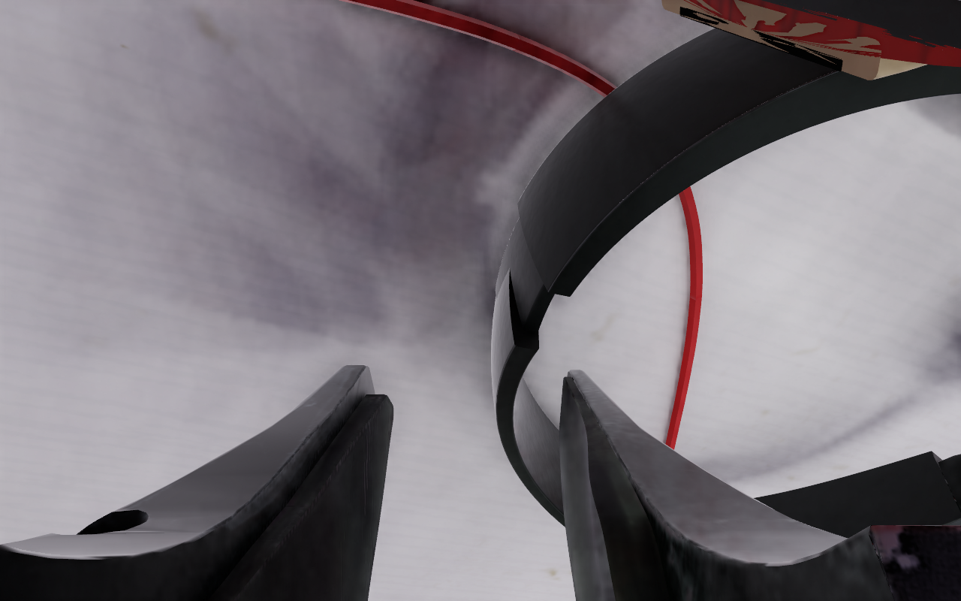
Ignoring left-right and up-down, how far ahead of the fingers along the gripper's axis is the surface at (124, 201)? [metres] 0.012
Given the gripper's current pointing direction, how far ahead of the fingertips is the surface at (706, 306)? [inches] 1.1
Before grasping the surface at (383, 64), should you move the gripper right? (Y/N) N
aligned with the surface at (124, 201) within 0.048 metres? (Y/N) N
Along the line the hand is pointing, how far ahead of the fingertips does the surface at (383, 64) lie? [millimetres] 24
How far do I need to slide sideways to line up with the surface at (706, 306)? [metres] 0.055 to the right
